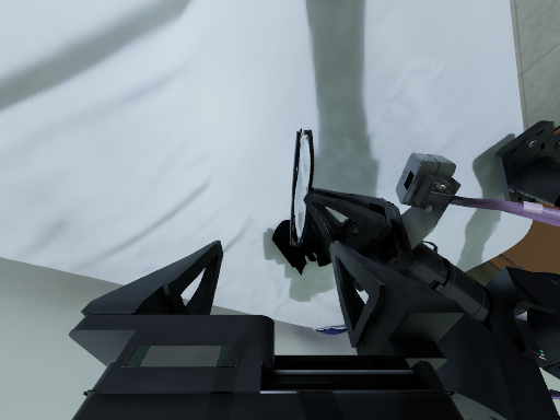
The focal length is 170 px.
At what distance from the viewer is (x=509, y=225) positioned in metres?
0.462

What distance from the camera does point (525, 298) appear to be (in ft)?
0.457

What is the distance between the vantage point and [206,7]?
0.175 m

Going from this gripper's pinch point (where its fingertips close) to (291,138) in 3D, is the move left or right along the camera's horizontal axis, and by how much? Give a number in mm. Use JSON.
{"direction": "right", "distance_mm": 20}

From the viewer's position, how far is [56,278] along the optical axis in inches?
16.73

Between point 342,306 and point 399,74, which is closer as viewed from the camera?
point 342,306

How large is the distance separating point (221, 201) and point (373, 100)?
286 millimetres

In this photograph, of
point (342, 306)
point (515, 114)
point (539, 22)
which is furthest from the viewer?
point (539, 22)

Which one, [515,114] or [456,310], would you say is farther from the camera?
[515,114]

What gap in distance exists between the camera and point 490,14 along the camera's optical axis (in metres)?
0.209

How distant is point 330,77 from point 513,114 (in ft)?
1.075

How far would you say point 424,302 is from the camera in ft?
0.216

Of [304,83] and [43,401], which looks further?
[43,401]

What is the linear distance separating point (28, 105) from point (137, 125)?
0.109 metres

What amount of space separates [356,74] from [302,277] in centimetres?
44.0

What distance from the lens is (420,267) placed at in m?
0.165

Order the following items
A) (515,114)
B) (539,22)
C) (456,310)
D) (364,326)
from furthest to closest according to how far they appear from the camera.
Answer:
1. (539,22)
2. (515,114)
3. (364,326)
4. (456,310)

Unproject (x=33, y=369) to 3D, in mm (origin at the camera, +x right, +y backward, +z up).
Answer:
(-471, -328, -304)

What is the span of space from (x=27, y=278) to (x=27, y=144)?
15.85 inches

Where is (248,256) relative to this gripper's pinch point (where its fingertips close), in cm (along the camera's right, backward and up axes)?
(-7.0, -25.6, -7.8)

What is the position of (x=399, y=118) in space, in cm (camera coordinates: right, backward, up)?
(18.6, -26.6, 14.2)

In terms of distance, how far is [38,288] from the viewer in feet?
1.302

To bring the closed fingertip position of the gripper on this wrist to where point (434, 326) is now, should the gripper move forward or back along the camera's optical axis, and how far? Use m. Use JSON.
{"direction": "back", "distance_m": 0.075}

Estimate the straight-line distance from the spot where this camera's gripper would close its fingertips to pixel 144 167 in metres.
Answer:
0.242

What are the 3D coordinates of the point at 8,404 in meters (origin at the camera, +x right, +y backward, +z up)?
(-0.464, -0.293, -0.331)

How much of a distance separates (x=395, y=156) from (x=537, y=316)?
0.802 feet

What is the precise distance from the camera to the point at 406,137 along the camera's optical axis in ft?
0.937
